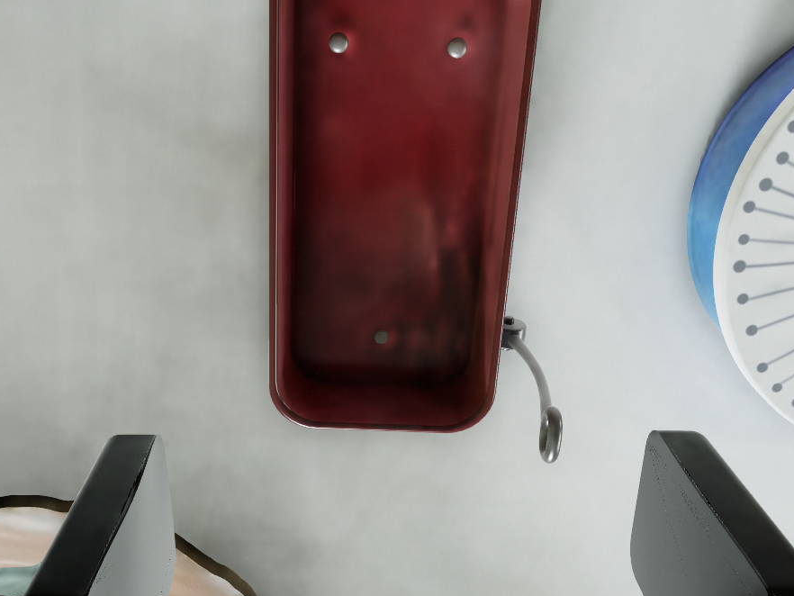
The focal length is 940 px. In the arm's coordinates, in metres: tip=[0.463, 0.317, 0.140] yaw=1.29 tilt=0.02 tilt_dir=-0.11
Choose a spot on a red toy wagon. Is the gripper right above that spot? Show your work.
Red toy wagon: pixel (354, 303)
Spot straight below the gripper: (380, 274)
Gap right in the image ≈ -0.005 m
Gap up in the image ≈ -0.007 m
Image right, in the arm's axes = (cos(yaw), sin(yaw)) = (cos(1.29), sin(1.29)) = (0.277, 0.961)
Image up, in the arm's axes = (-sin(yaw), cos(yaw)) = (-0.961, 0.277)
Move = gap right · image right + gap up · image up = -0.005 · (0.277, 0.961) + (-0.007) · (-0.961, 0.277) = (0.005, -0.007) m
New position = tip + move = (0.463, 0.317) + (0.005, -0.007) = (0.468, 0.310) m
Distance to move = √(0.005² + (-0.007)²) = 0.009 m
Lined up (within 0.02 m)? 0.009 < 0.02, so yes
